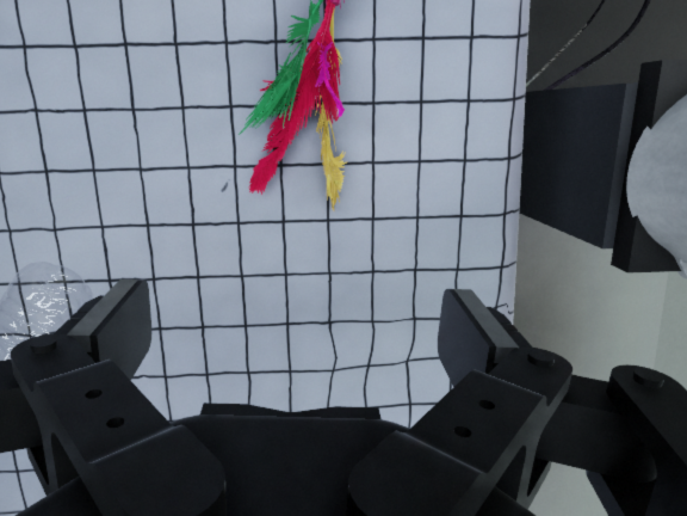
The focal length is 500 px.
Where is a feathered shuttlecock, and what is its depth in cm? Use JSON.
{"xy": [308, 71], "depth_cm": 37.3}
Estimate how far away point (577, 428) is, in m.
0.10
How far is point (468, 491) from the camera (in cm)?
5.9
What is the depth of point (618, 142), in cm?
42.5
